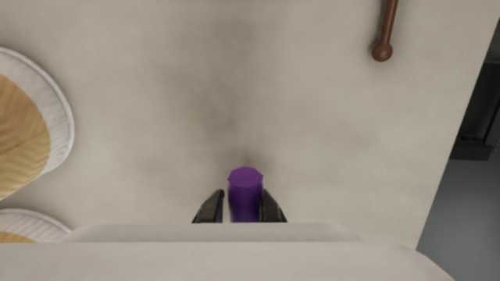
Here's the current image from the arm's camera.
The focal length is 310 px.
* **the thin brown rod at column 380, row 51 left-right offset relative to the gripper:** 6 cm to the right
